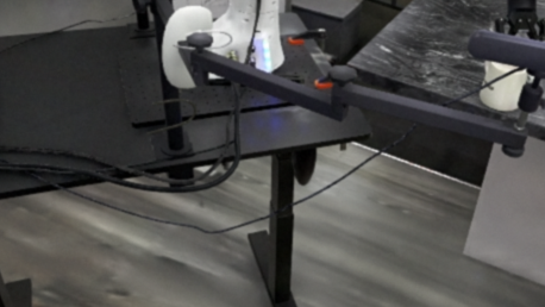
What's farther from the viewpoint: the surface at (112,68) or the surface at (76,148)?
The surface at (112,68) is the farther one.
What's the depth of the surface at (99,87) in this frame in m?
I'd estimate 1.49 metres.
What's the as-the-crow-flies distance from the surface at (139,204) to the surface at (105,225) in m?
Looks like 0.16 metres.
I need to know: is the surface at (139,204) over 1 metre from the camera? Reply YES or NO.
YES.
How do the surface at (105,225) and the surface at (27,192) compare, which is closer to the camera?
Looks like the surface at (27,192).
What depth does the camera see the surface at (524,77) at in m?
Maybe 1.39 metres.
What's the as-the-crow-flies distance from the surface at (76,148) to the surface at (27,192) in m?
The distance is about 0.13 metres.
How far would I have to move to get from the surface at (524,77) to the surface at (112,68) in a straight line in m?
About 0.96 metres apart.
